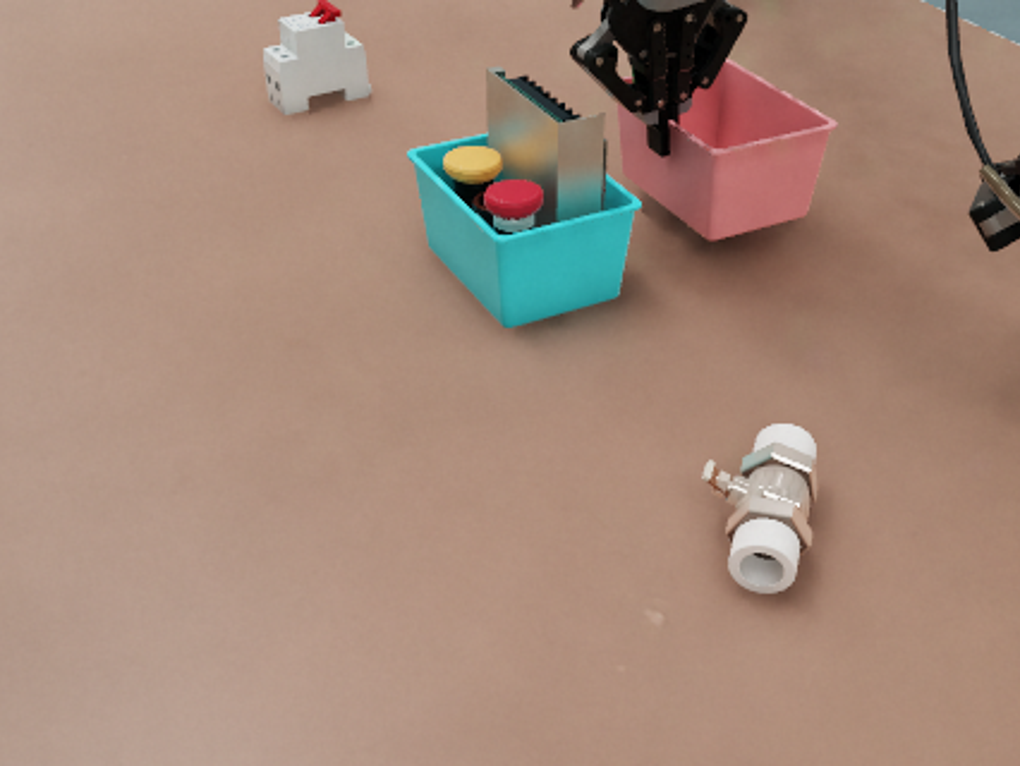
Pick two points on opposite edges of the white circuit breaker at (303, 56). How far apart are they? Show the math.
True span ~ 8.6 cm
Edges: (263, 66), (361, 44)
Apparent span = sqrt((361 - 263)**2 + (66 - 44)**2) = 100 px
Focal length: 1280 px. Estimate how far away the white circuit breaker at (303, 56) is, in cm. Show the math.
Distance from the camera = focal length * true span / apparent span = 1280 * 8.6 / 100 = 110.1 cm
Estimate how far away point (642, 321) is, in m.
0.87
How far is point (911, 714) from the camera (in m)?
0.60
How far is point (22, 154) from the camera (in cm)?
103.8
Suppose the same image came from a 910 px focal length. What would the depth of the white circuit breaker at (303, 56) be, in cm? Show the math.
Distance from the camera = focal length * true span / apparent span = 910 * 8.6 / 100 = 78.3 cm
